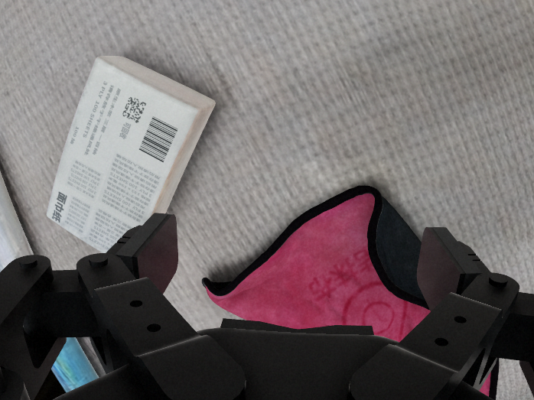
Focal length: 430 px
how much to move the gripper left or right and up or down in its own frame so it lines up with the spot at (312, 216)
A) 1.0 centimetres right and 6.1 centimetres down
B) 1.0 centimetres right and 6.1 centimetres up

A)

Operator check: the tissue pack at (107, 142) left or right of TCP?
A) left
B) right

A)

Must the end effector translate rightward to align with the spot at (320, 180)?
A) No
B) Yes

B)

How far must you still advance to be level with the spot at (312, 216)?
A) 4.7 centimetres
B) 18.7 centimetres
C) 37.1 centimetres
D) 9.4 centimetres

B)

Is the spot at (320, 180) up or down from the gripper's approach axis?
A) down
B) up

A)

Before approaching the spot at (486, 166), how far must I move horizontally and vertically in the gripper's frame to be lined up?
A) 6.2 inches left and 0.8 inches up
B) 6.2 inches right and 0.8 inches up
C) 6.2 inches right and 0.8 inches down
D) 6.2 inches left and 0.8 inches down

C)

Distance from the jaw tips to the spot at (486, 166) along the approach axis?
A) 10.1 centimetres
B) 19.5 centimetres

B)

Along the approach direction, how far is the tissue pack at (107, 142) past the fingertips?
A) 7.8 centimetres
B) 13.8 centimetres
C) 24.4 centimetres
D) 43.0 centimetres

B)

